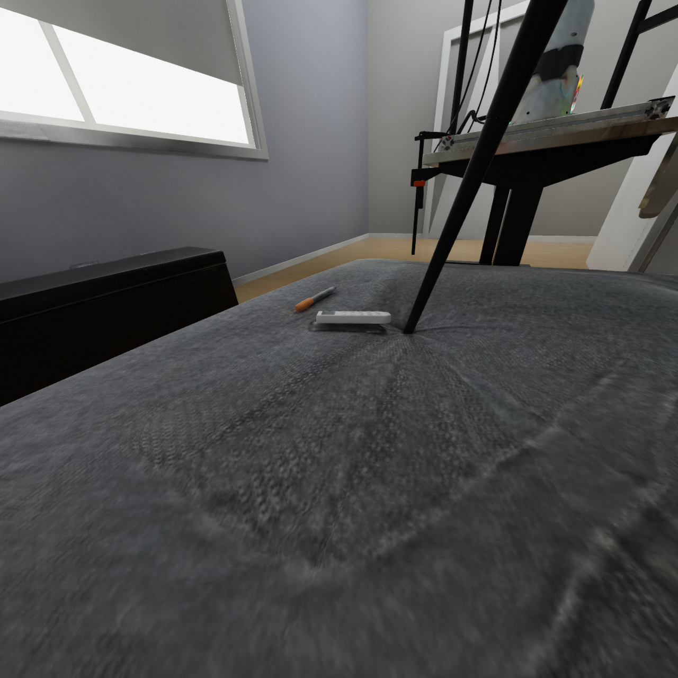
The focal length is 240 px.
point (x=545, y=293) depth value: 46.7 cm
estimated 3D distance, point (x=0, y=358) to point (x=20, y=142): 102.3 cm
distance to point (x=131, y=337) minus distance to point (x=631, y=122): 50.5 cm
